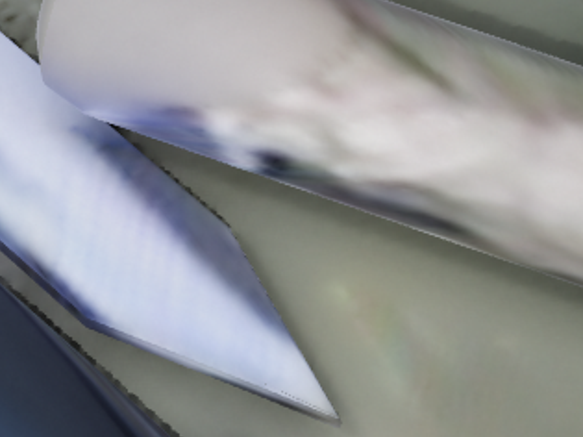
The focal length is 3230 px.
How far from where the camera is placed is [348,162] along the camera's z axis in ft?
1.740

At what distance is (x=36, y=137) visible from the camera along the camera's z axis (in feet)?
1.810

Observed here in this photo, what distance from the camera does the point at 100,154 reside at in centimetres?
55.1

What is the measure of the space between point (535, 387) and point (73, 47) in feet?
0.314

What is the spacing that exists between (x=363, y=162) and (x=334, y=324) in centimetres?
3.0

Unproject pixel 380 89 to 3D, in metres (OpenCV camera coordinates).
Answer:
(0.014, -0.021, 0.527)

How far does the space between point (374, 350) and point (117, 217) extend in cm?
4.9

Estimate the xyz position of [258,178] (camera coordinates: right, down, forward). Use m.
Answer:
(-0.006, -0.007, 0.557)

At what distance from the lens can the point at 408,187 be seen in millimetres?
530

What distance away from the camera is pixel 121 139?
553mm

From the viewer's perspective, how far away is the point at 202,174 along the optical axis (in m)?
0.556

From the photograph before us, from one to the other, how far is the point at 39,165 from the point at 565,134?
9.1 centimetres

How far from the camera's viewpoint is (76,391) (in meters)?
0.505

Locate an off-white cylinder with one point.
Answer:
[148,63]

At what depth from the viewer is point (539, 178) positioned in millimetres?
523
